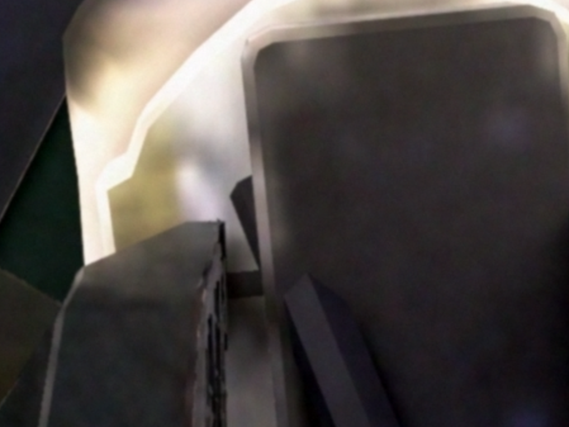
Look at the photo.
<question>Range to the spot at pixel (444, 375)?
[A] 227 mm
[B] 494 mm
[C] 48 mm
[D] 104 mm</question>
<answer>[D]</answer>
<question>Range to the spot at pixel (180, 256)?
[A] 92 mm
[B] 42 mm</question>
<answer>[A]</answer>
<question>I'm trying to tell which is farther from the camera, the spot at pixel (318, 121) or the spot at pixel (148, 98).
[A] the spot at pixel (318, 121)
[B] the spot at pixel (148, 98)</question>
<answer>[B]</answer>
<question>What is the depth value of the spot at pixel (236, 397)?
[A] 113 mm
[B] 15 mm
[C] 58 mm
[D] 30 mm</question>
<answer>[A]</answer>
<question>camera to the spot at pixel (279, 207) distance pls
[A] 71 mm
[B] 35 mm
[C] 50 mm
[D] 102 mm</question>
<answer>[D]</answer>
<question>depth from camera for the spot at pixel (531, 188)
[A] 232 mm
[B] 154 mm
[C] 102 mm
[D] 68 mm</question>
<answer>[C]</answer>
<question>Any idea how far the spot at pixel (444, 375) is from the spot at pixel (531, 188)?
[A] 14 mm
[B] 30 mm</question>
<answer>[A]</answer>
